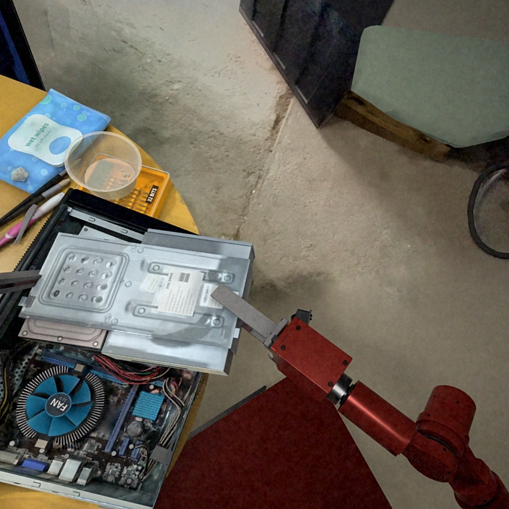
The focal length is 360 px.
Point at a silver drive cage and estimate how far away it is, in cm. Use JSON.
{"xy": [78, 281], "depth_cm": 44.8}
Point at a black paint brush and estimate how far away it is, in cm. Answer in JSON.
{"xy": [47, 193], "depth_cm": 60.8}
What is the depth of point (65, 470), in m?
0.48
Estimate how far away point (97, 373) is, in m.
0.54
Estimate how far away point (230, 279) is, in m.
0.46
